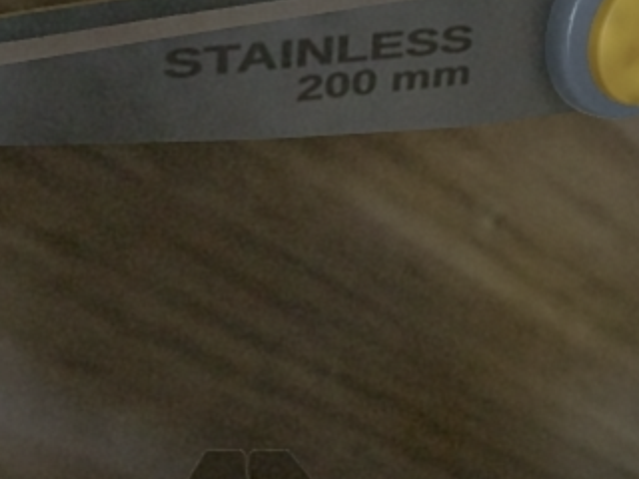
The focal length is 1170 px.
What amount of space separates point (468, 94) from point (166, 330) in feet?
0.132

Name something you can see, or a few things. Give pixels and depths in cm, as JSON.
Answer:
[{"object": "grey scissors", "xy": [332, 36], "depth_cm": 11.4}]

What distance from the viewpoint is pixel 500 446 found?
0.155m

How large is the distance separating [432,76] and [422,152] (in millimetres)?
15

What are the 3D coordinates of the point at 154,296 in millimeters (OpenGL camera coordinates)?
(-17, -6, -124)

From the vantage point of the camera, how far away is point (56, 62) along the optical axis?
0.331 feet

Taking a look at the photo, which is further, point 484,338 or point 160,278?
point 484,338

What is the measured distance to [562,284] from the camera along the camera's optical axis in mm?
151

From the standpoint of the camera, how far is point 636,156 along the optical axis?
0.150 metres

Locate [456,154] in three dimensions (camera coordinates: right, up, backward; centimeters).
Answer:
(1.5, 1.0, -13.7)

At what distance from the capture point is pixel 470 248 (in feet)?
0.467

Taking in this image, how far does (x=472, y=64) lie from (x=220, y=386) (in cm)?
4.4

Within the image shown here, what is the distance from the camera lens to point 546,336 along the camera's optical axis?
15.3cm

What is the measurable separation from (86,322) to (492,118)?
0.048 metres

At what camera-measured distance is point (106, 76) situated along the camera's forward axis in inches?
4.08

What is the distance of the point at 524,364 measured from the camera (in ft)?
0.501
